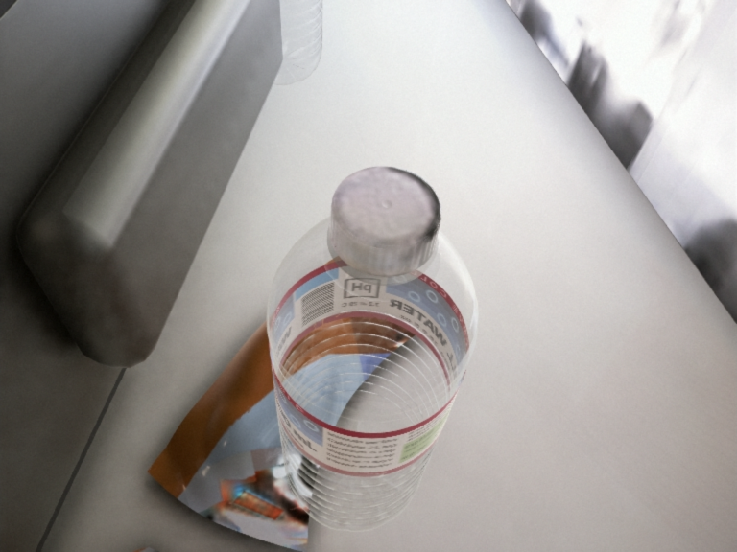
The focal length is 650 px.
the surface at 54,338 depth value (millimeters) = 246
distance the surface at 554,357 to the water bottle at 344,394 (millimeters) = 216
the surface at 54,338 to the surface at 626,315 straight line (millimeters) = 301
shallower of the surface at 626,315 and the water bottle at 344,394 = water bottle at 344,394
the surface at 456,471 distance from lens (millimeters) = 320
